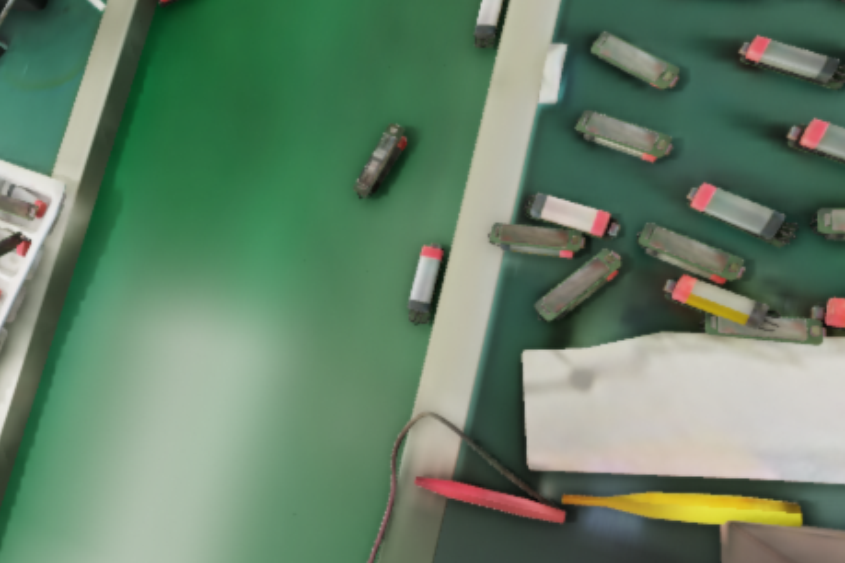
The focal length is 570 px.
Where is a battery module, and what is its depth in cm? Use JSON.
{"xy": [536, 236], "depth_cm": 43.0}
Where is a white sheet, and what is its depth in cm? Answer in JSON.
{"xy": [833, 425], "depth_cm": 35.1}
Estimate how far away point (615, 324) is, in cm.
41.3
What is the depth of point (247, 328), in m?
0.538
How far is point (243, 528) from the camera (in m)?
0.503
